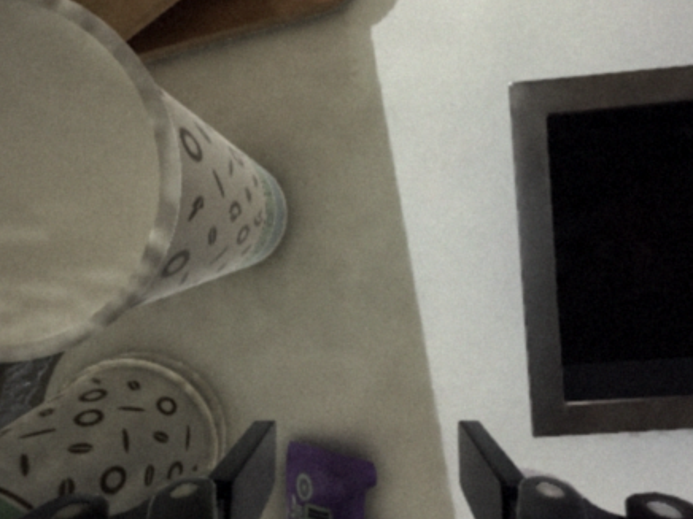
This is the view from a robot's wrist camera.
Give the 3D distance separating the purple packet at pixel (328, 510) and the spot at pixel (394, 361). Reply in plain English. Approximately 78mm.
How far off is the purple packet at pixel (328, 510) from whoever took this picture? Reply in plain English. It's about 169mm away.
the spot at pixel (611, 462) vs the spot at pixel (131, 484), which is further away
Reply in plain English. The spot at pixel (611, 462) lies farther out.
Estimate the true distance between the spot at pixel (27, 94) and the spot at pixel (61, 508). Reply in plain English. approx 99mm
